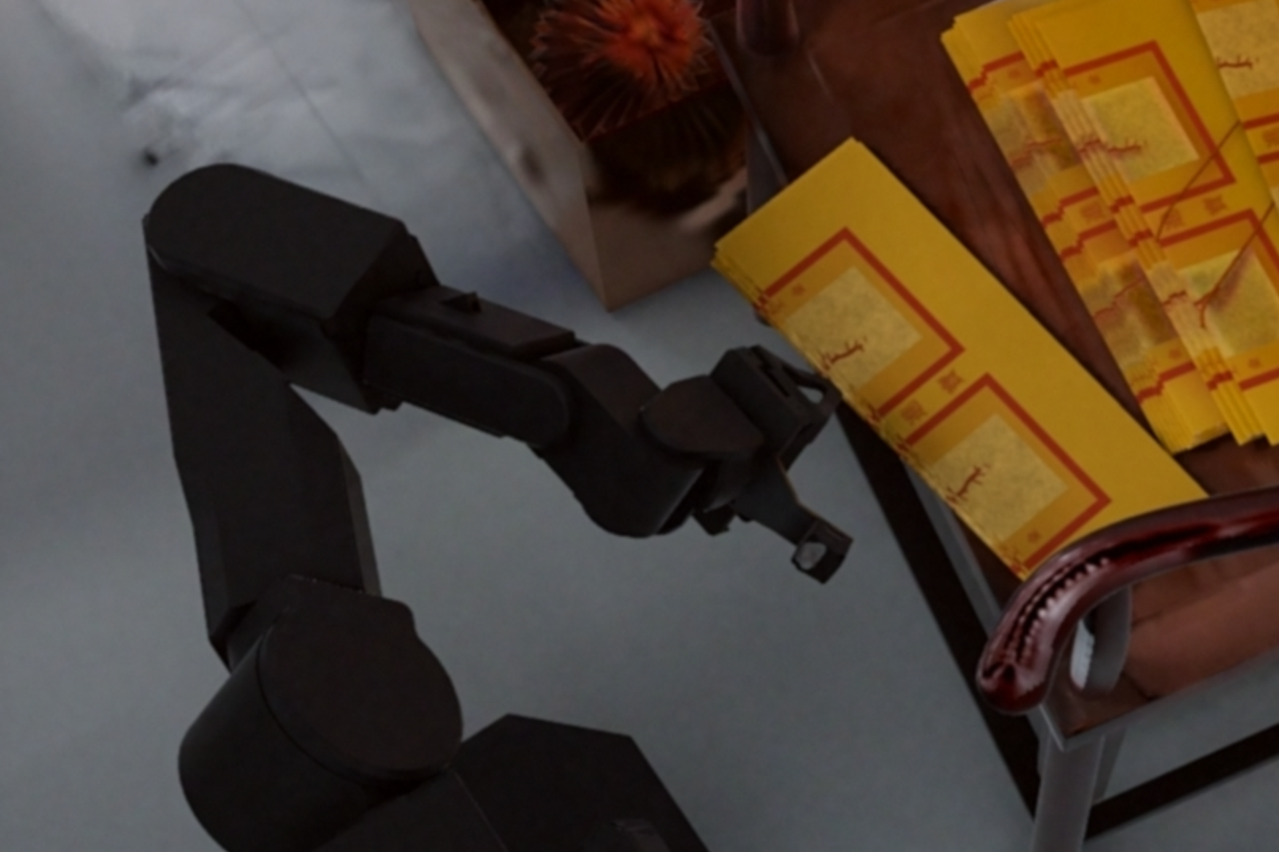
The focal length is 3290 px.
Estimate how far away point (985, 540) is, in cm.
208.1
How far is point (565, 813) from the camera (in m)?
2.245
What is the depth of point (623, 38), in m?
2.407
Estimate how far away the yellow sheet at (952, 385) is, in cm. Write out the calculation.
Actual size ~ 11.9 cm
Opposite edges: (900, 436), (1028, 312)
Size in pixels = sqrt((1028 - 900)**2 + (436 - 312)**2) = 178 px
Distance = focal length * actual size / size in pixels = 3290 * 11.9 / 178 = 219.9 cm
